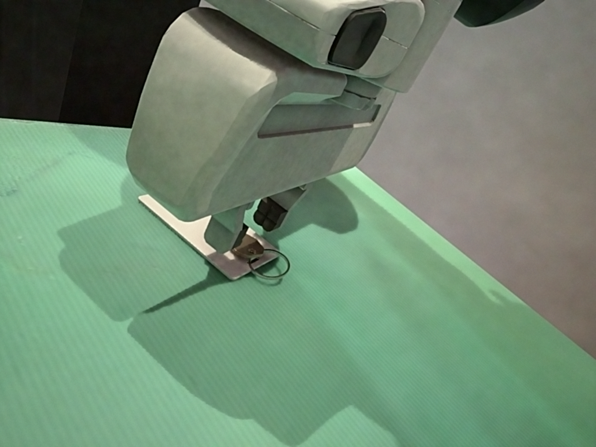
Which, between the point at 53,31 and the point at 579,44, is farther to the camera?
the point at 579,44

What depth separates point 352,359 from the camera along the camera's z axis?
0.25m

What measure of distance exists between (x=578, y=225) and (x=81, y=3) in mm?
713

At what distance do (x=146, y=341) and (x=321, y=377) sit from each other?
3.53 inches

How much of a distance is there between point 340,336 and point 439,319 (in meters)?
0.11

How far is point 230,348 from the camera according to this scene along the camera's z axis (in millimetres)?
216

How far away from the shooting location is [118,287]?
8.50 inches

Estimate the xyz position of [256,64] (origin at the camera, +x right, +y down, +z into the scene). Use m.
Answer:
(-0.014, -0.054, 0.151)

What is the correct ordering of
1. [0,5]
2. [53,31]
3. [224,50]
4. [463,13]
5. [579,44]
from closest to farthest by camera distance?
[224,50] → [463,13] → [53,31] → [0,5] → [579,44]

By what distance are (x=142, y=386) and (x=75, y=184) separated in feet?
0.47

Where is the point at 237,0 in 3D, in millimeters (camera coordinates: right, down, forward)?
(-20, -76, 149)

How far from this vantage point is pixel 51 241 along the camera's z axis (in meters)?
0.22

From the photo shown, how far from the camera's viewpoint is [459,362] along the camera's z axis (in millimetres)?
295

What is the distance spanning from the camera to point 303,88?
16.5 centimetres

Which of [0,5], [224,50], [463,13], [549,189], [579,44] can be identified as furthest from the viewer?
[549,189]

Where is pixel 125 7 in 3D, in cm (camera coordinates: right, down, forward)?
(-16.5, -20.7, 42.2)

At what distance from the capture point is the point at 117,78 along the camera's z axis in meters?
0.46

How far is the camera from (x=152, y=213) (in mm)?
277

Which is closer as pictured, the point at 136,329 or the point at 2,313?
the point at 2,313

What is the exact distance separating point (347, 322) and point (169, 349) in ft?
0.38

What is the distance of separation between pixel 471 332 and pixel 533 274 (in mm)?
460

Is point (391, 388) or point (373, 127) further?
point (373, 127)

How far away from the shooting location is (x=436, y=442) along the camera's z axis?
0.23 metres
